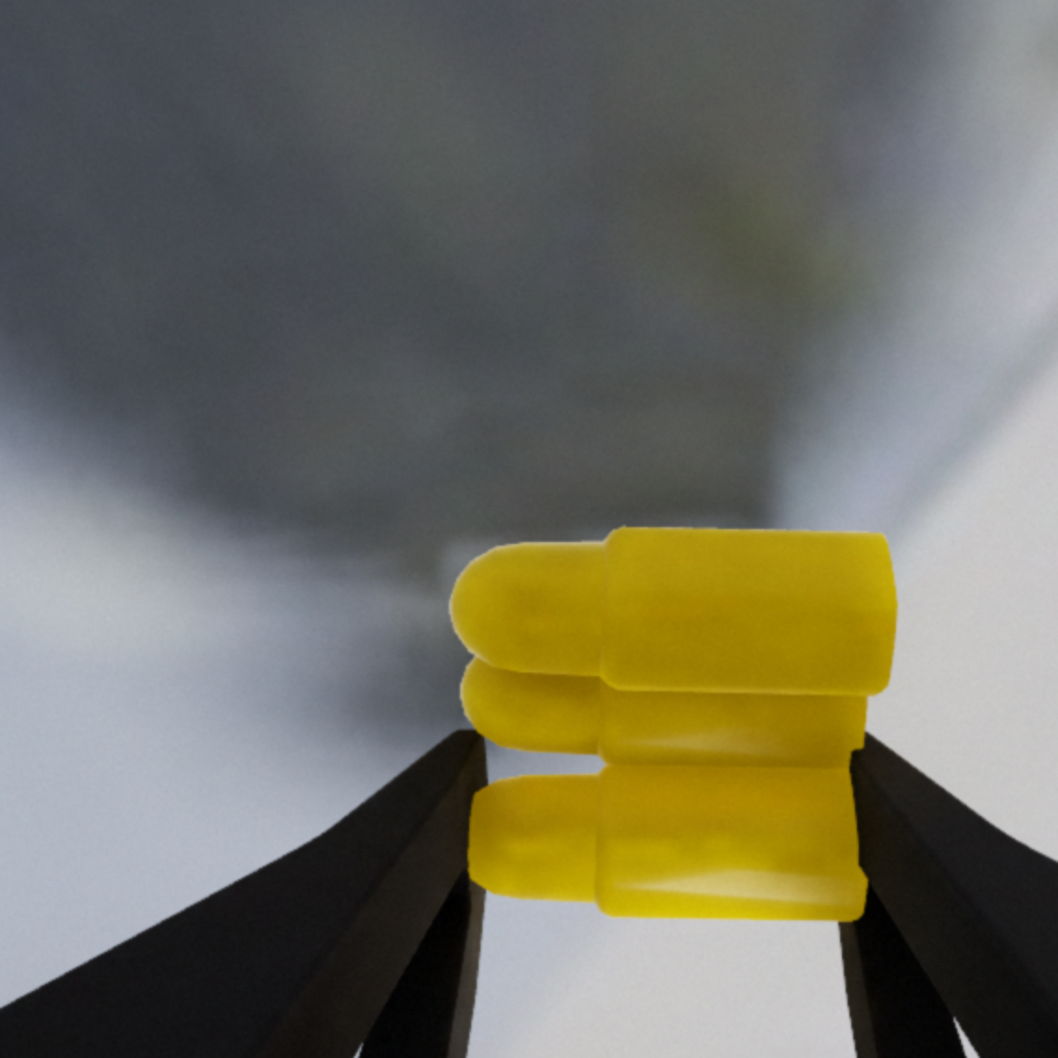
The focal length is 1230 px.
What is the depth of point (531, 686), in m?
0.12
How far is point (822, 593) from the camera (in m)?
0.10
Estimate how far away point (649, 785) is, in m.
0.12
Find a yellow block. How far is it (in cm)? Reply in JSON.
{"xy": [718, 682], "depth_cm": 10.6}
